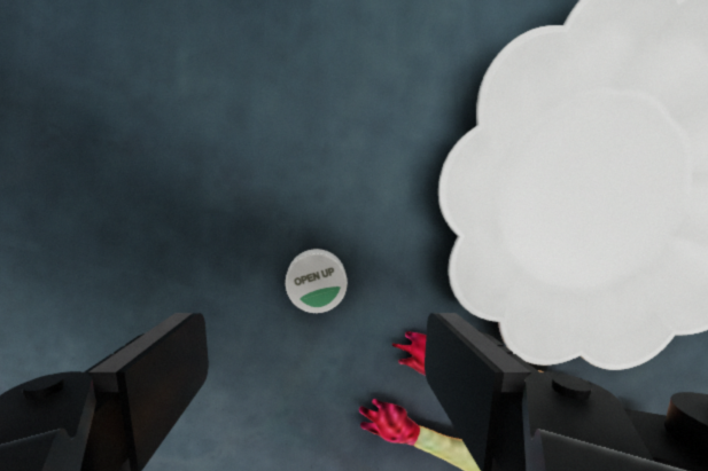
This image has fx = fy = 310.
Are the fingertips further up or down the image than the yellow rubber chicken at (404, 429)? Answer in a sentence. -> The fingertips are further up in the image.
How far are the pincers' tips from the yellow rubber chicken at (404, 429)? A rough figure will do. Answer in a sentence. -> The distance from the fingertips to the yellow rubber chicken at (404, 429) is 11 cm.
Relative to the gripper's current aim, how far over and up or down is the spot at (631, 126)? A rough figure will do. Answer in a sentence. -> To center the spot at (631, 126) on the tool axis, the gripper moves 15 cm to the right and 8 cm up.
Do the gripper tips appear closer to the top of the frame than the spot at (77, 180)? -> No.
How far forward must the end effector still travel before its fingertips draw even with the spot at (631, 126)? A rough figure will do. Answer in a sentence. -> In the gripper's forward direction, the gap from the tips to the spot at (631, 126) measures 8 cm.
